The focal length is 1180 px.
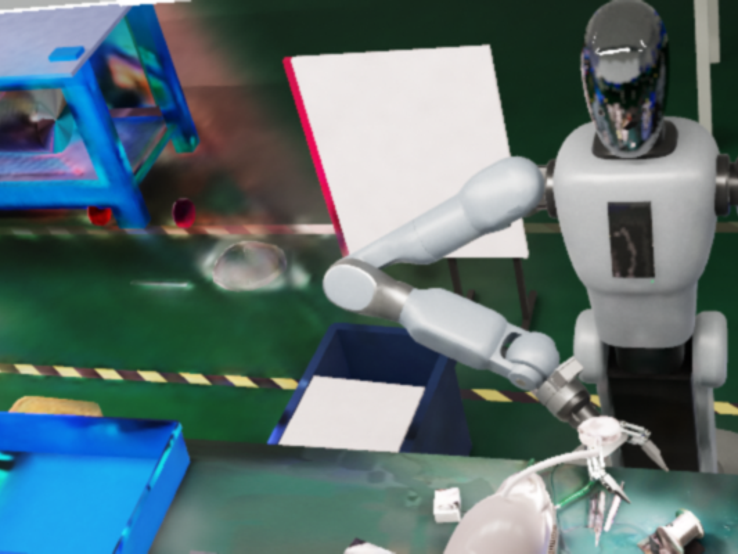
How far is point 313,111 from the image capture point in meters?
3.304

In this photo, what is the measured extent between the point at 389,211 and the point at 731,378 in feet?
3.528

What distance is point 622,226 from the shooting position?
194.8 centimetres

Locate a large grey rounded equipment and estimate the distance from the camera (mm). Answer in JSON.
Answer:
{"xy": [508, 518], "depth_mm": 1820}

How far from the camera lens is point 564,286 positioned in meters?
3.750

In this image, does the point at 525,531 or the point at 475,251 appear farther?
the point at 475,251

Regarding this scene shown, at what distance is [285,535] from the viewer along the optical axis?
2.237 m

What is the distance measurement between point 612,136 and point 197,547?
110.3 cm

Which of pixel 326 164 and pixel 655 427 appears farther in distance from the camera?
pixel 326 164

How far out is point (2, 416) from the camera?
2.515 m

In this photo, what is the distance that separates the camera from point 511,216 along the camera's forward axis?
204.1 centimetres

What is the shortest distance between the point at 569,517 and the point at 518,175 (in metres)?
0.628

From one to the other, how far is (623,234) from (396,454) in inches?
26.75

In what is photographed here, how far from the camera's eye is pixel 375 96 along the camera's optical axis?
3.217 m

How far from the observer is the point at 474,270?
390.3 cm

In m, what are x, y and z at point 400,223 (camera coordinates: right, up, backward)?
(0.094, 0.158, -3.486)

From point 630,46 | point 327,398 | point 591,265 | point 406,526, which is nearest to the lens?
point 630,46

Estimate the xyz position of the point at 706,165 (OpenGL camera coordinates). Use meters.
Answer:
(0.546, 0.180, -1.914)
